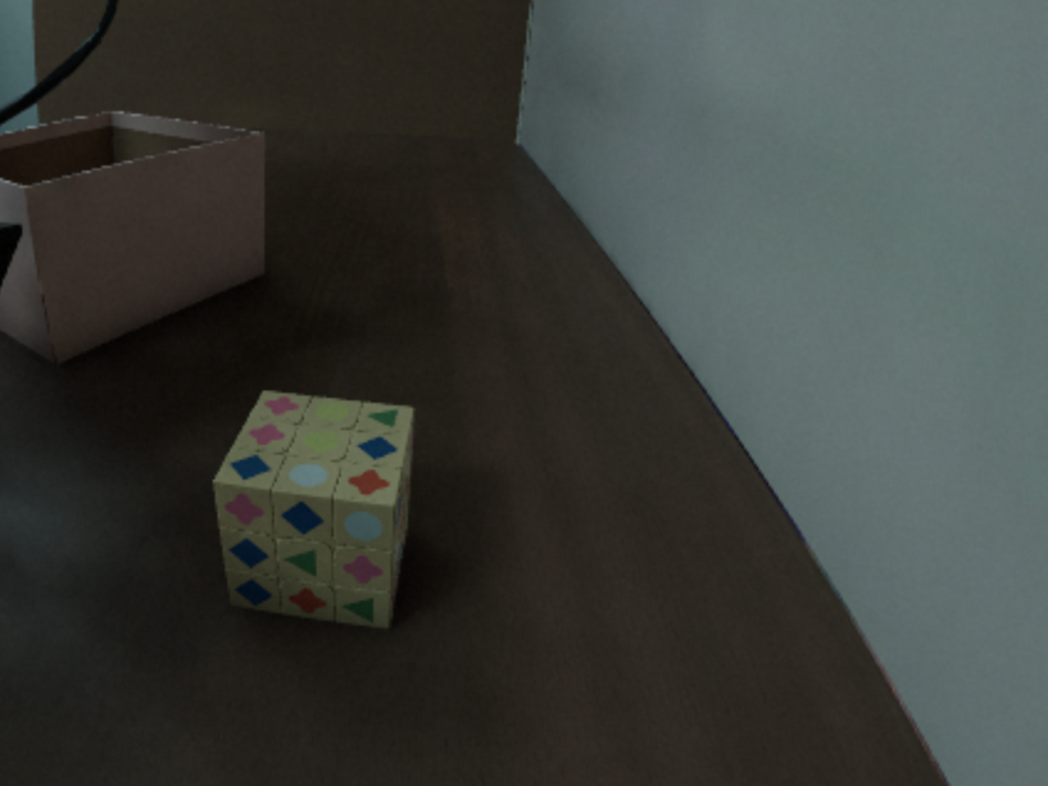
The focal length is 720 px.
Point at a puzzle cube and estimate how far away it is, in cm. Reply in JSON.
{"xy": [283, 547], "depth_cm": 21.4}
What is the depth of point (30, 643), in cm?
19.6
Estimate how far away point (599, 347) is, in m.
0.437
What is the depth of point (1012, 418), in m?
0.165
